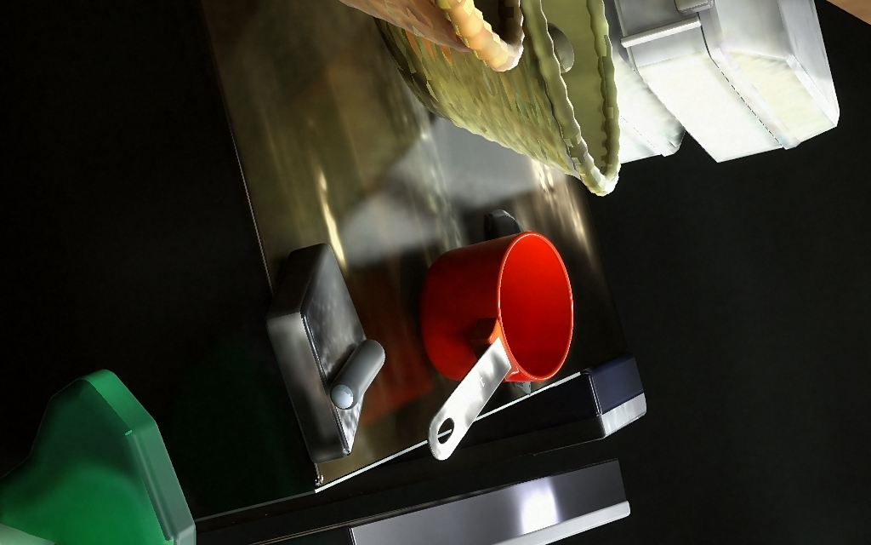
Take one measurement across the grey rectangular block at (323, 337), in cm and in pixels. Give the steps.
True size ≈ 6.5 cm
Endpoints: (294, 250), (356, 431)
Size in pixels = √((356 - 294)² + (431 - 250)²) = 191 px
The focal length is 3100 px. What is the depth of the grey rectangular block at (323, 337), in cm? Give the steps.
Distance from the camera = focal length · true size / size in pixels = 3100 · 6.5 / 191 = 105.5 cm
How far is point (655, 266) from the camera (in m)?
1.607
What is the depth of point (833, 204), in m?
1.582
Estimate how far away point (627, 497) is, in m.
1.610
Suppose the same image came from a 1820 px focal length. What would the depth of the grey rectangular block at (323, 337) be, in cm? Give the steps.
Distance from the camera = focal length · true size / size in pixels = 1820 · 6.5 / 191 = 61.9 cm
